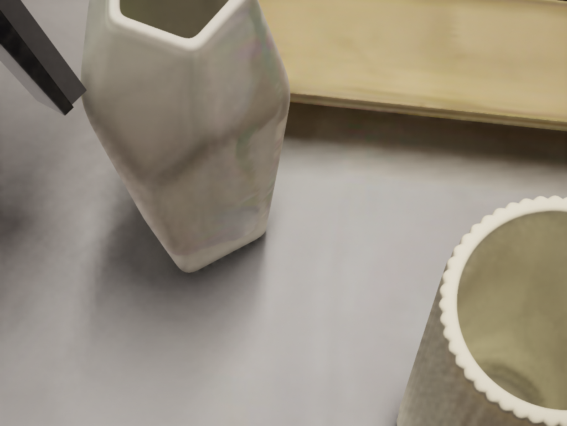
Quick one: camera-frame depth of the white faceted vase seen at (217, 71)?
42.0 centimetres.
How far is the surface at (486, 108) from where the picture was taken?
57.5 centimetres.
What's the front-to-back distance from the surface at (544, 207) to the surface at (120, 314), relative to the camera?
19.8 centimetres.
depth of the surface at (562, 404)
54.0 centimetres.
